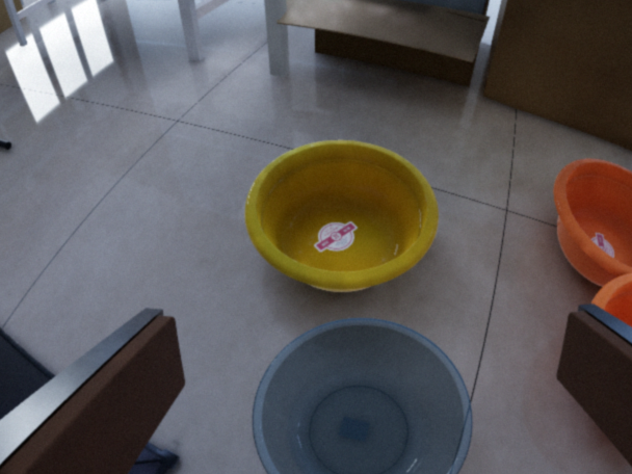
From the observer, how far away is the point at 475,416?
0.522m

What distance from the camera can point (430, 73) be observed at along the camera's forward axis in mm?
1066

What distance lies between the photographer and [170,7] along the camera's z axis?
4.999ft

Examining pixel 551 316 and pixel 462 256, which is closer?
pixel 551 316

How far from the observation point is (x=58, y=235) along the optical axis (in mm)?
751

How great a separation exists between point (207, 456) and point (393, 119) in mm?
817

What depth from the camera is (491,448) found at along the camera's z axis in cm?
49.0

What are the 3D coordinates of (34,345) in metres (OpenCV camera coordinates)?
(-0.507, 0.197, 0.598)

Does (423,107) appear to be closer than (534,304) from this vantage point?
No

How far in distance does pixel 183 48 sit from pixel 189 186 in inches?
27.65

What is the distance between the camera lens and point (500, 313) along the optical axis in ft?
2.043

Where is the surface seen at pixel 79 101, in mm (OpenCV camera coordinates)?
(-741, -409, 1074)

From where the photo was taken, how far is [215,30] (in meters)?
1.316

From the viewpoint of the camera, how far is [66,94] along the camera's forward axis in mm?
1113

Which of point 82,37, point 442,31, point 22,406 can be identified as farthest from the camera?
point 82,37

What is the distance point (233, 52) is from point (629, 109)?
46.51 inches

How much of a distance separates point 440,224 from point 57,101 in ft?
3.939
